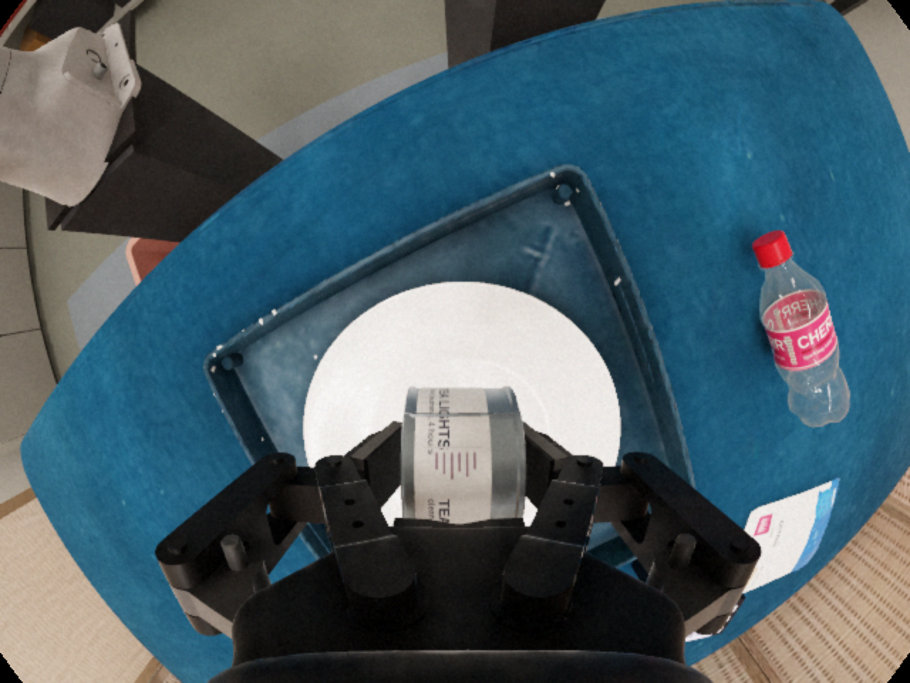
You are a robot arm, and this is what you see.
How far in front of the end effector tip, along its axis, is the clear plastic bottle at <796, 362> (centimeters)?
5.5 cm

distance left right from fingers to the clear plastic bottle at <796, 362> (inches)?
right by 9.9 in

